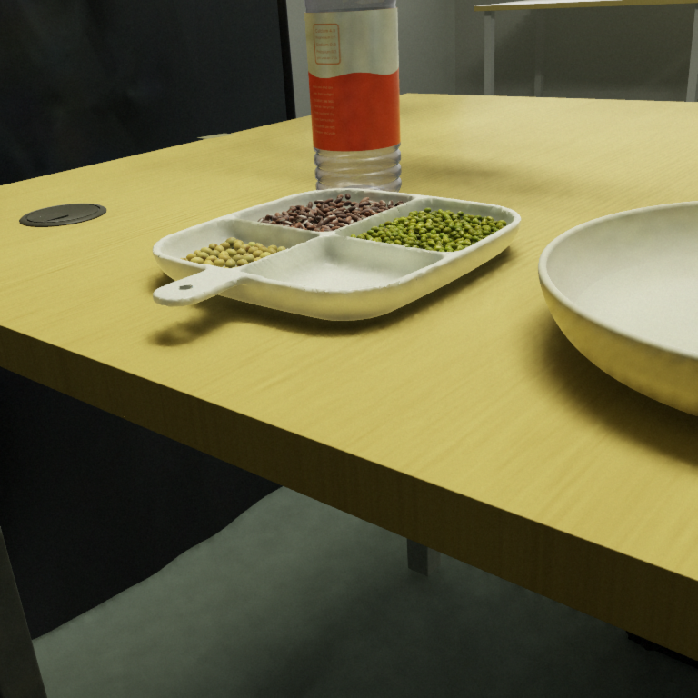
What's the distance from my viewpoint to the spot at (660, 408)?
28.8 centimeters
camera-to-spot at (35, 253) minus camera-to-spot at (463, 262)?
11.6 centimeters
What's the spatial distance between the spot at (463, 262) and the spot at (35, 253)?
27.6 centimeters
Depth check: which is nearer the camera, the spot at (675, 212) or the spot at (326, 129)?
The spot at (675, 212)
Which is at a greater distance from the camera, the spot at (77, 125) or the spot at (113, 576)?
The spot at (113, 576)
